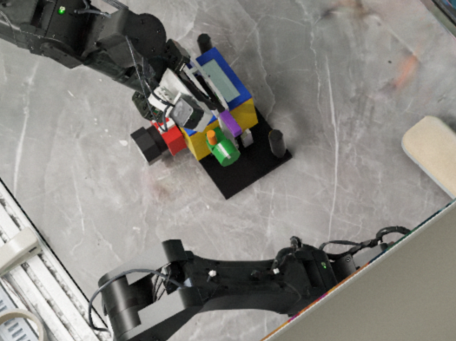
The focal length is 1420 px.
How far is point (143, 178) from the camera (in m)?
2.201
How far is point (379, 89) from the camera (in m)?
2.206
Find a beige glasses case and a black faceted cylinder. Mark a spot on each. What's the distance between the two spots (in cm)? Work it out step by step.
Beige glasses case: at (426, 142), depth ≈ 211.2 cm
Black faceted cylinder: at (149, 147), depth ≈ 211.3 cm
Difference in the image plane ≈ 41.1 cm
Depth difference = 211.3 - 211.2 = 0.1 cm
Straight-line distance = √(difference in the image plane² + depth difference²) = √(41.1² + 0.1²) = 41.1 cm
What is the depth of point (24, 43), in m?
1.839
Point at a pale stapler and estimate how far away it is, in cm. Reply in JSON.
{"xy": [9, 254], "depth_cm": 213.1}
